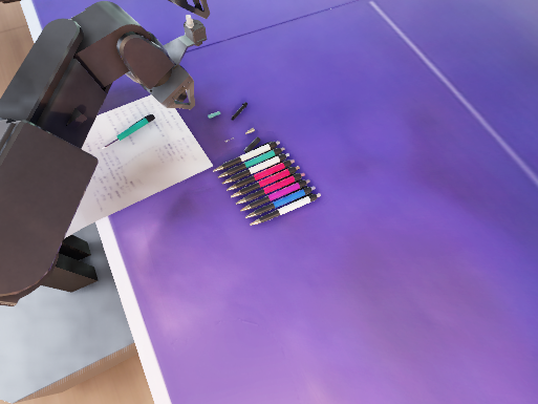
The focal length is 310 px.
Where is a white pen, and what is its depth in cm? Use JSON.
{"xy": [288, 207], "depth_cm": 55.6}
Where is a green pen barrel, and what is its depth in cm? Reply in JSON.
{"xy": [133, 127], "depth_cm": 59.5}
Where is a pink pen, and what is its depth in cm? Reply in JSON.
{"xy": [267, 171], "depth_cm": 58.2}
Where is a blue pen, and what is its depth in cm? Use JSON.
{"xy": [304, 190], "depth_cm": 57.1}
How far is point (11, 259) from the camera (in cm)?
29.4
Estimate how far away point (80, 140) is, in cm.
39.0
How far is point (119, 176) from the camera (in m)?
0.565
